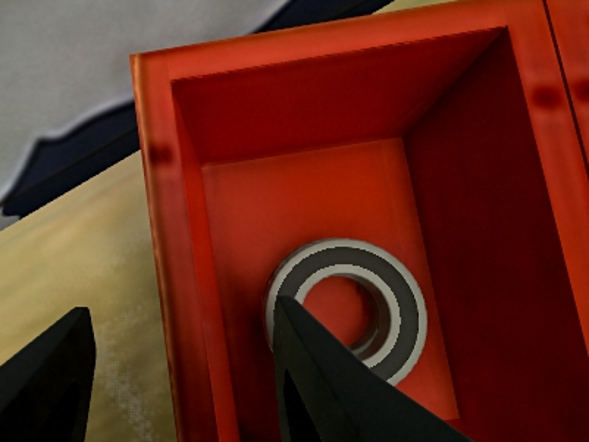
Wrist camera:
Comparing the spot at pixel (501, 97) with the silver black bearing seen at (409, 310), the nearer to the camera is the spot at pixel (501, 97).
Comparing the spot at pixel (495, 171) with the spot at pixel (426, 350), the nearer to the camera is the spot at pixel (495, 171).
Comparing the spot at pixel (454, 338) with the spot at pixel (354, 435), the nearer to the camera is the spot at pixel (354, 435).
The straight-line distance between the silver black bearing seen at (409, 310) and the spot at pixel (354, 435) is 0.121 metres.
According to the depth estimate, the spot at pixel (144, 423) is 0.176 metres from the camera.
